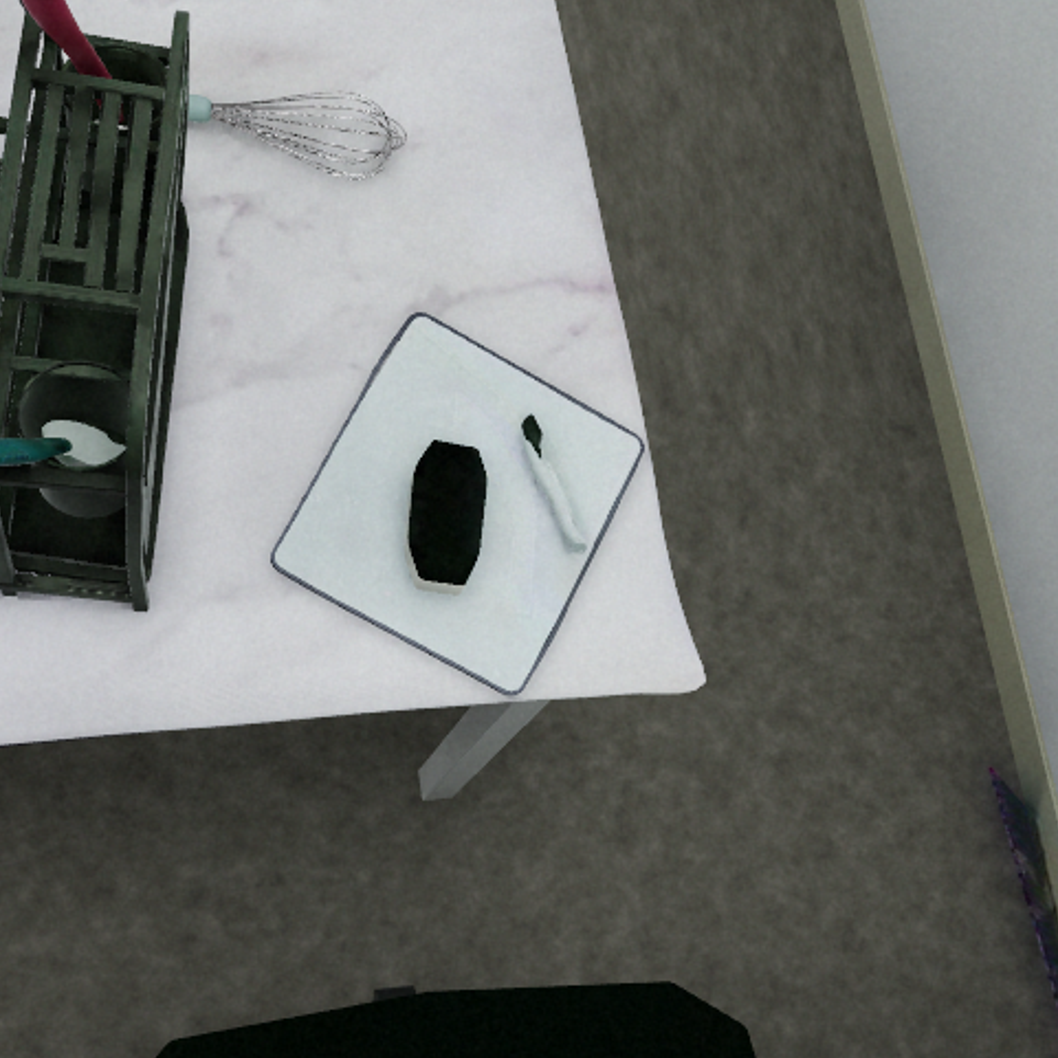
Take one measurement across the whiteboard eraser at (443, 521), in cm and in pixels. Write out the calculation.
Physical size ≈ 12.1 cm
Opposite edges: (436, 593), (452, 442)
Size in pixels = √((452 - 436)² + (593 - 442)²) = 152 px
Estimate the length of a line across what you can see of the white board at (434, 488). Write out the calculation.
Physical size ≈ 22.2 cm
Opposite edges: (338, 435), (584, 572)
Size in pixels = √((584 - 338)² + (572 - 435)²) = 282 px
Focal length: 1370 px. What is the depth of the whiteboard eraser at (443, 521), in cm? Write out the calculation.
Distance from the camera = focal length × physical size / size in pixels = 1370 × 12.1 / 152 = 109.1 cm
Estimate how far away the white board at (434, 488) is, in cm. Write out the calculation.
Distance from the camera = focal length × physical size / size in pixels = 1370 × 22.2 / 282 = 107.9 cm
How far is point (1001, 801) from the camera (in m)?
1.915
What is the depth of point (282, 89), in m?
1.187
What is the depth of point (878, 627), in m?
1.966
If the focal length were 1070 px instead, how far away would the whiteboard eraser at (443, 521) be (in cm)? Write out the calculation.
Distance from the camera = focal length × physical size / size in pixels = 1070 × 12.1 / 152 = 85.2 cm
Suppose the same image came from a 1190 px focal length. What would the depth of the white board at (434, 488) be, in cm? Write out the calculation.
Distance from the camera = focal length × physical size / size in pixels = 1190 × 22.2 / 282 = 93.7 cm
